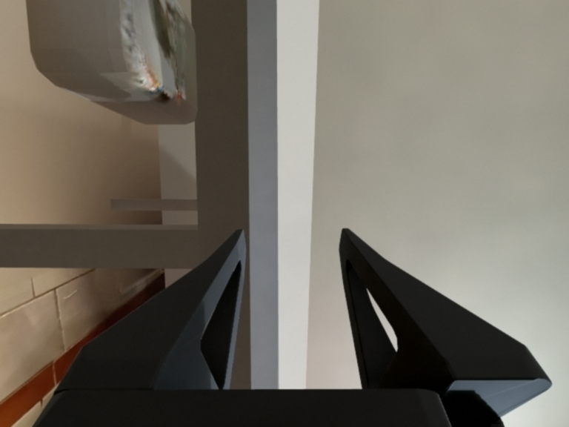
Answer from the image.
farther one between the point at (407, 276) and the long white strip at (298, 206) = long white strip at (298, 206)
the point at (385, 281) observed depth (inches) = 2.9
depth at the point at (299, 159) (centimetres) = 11.6
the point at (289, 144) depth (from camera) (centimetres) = 11.4
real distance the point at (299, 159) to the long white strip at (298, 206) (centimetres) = 2.2
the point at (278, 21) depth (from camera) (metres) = 0.100
